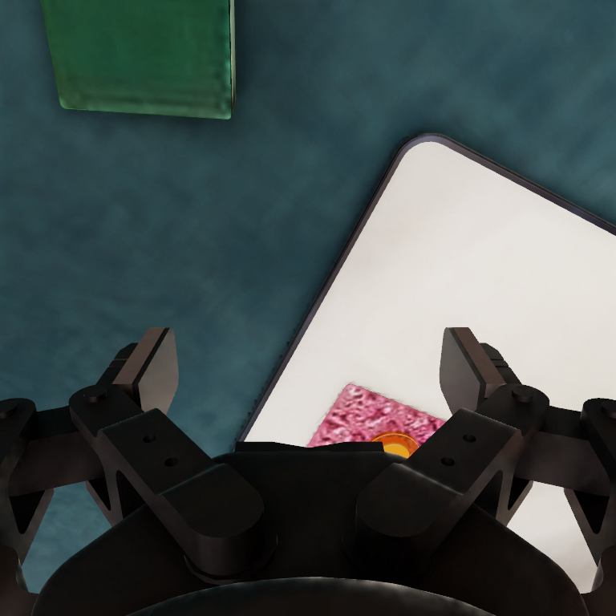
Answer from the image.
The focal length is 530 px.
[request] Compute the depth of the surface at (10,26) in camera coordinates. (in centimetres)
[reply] 20.4cm or so.
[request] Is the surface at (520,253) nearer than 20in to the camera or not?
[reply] Yes.
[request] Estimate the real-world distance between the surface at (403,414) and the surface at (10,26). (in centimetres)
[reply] Approximately 24.6cm.
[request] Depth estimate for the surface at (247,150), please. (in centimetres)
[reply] 22.5cm.
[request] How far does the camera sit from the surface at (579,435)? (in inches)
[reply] 4.7in.
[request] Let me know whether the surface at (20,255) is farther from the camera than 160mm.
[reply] Yes.
